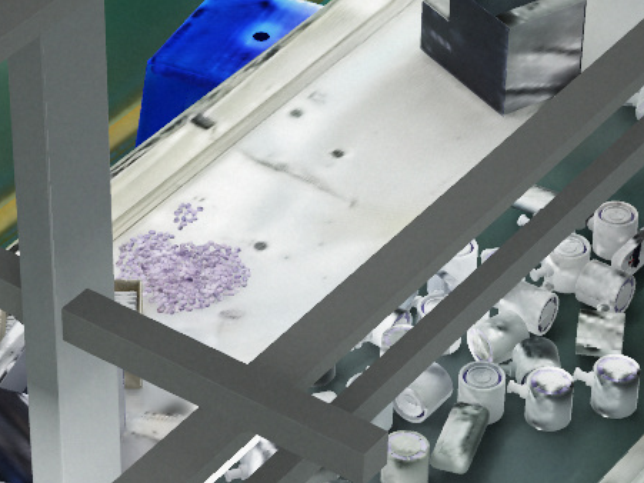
Question: What depth would a depth sensor at the camera report for the white cylinder seen at (479,403), in cm? Round it. Reply in plain English.
Answer: Roughly 330 centimeters from the viewpoint.

Question: What's the depth to the surface at (600,219), in cm? Round it. Reply in plain English.
Answer: It's 355 centimeters away.

Question: If I'm looking through this camera, how far away is the dark grey box seen at (533,26), in cm? Round it. Reply in plain English.
Answer: The dark grey box seen at (533,26) sits about 371 centimeters away.

